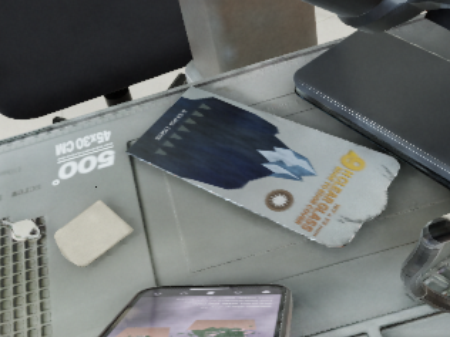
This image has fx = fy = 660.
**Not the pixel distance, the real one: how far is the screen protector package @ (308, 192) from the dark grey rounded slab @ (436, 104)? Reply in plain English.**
I'd say 9.4 cm.

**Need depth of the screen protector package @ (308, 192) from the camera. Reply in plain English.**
It's about 38.7 cm away.

